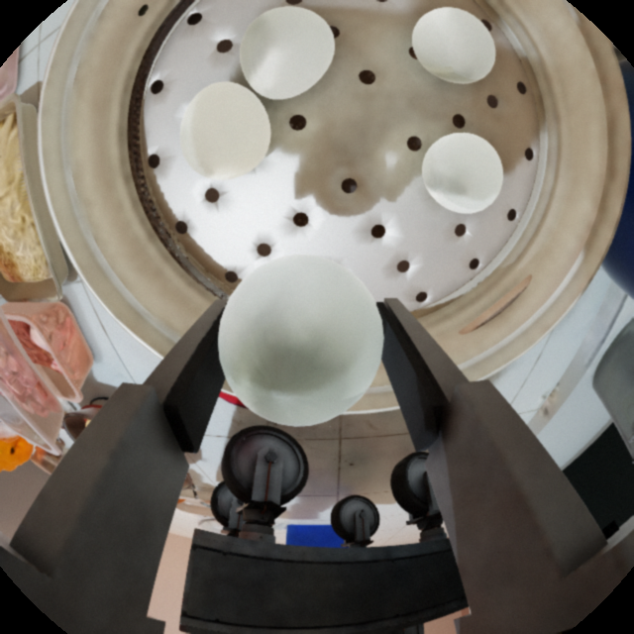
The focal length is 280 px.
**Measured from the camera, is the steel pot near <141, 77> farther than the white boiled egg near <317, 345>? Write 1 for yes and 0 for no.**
1

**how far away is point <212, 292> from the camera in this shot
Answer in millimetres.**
172

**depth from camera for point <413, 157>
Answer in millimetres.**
131

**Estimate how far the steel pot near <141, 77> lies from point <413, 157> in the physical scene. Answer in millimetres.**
162

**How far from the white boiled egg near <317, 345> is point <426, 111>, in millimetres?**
148

